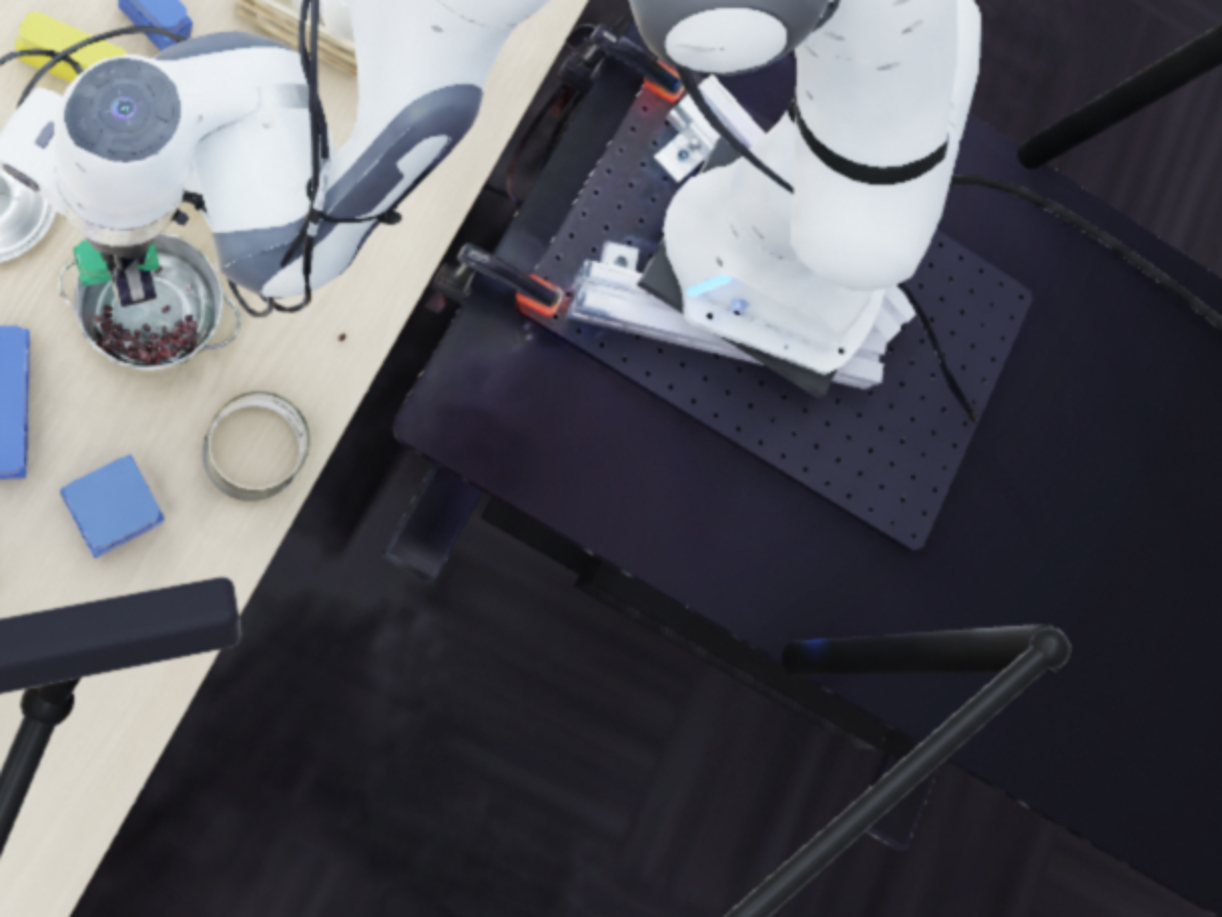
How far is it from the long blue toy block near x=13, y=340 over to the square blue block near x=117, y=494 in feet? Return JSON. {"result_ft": 0.5}
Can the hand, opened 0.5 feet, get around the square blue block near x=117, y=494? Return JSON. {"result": true}
